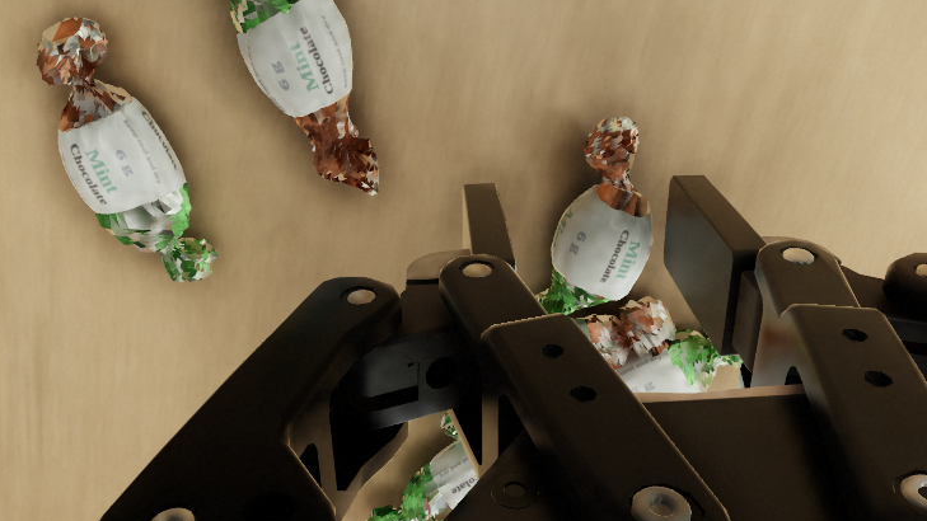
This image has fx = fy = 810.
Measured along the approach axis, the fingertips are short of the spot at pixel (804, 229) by 0.010m.
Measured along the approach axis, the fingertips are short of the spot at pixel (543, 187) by 0.011m.
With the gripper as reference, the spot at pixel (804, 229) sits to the right.
